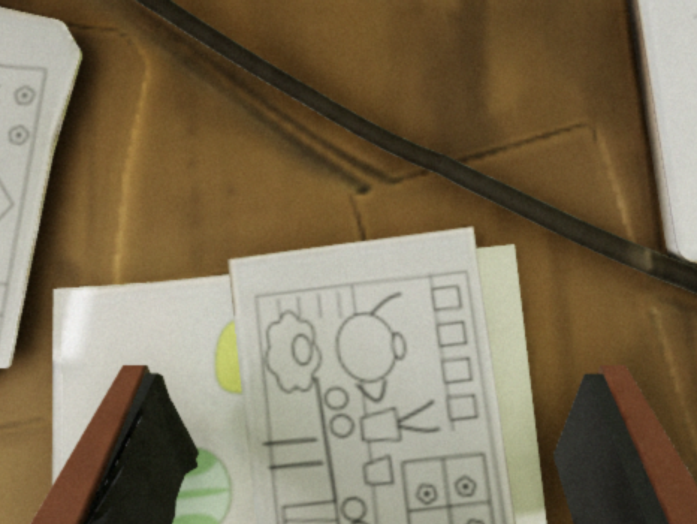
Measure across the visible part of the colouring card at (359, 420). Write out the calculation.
Actual size ≈ 5.7 cm
Edge pixels: (247, 435), (497, 404)
Size in the image = √((497 − 247)² + (435 − 404)²) = 252 px
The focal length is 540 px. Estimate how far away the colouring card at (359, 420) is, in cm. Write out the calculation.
Depth = focal length × actual size / size in the image = 540 × 5.7 / 252 = 12.2 cm
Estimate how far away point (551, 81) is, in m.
0.131
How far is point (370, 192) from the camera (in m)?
0.129
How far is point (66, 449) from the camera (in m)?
0.122
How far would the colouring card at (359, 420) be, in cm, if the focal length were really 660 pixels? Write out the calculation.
Depth = focal length × actual size / size in the image = 660 × 5.7 / 252 = 14.9 cm
